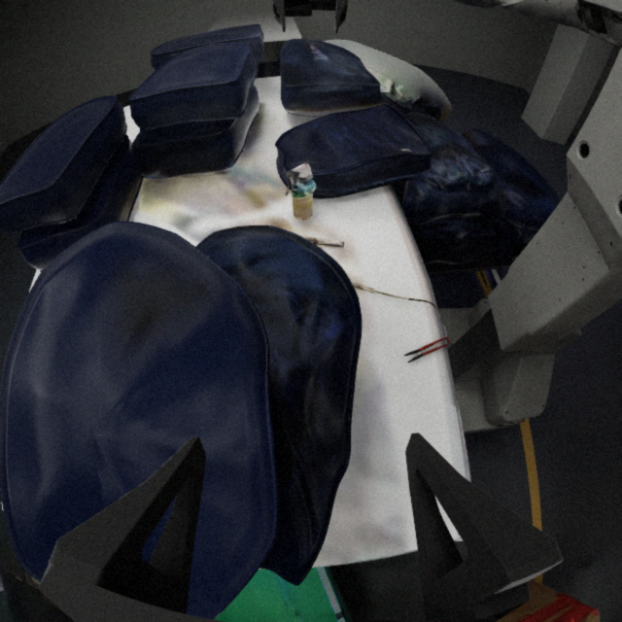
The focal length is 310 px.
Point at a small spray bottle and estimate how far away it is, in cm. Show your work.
Location: (303, 208)
Opposite edges: (286, 189), (313, 191)
Span in pixels = √((313 − 286)² + (191 − 189)²) = 27 px
Actual span ≈ 6.0 cm
Distance from the camera = focal length × actual span / span in pixels = 310 × 6.0 / 27 = 68.9 cm
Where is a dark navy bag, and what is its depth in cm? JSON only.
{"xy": [458, 229], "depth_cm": 74.7}
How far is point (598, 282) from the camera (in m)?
0.364
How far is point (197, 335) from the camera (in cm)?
27.1
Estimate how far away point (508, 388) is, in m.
0.882
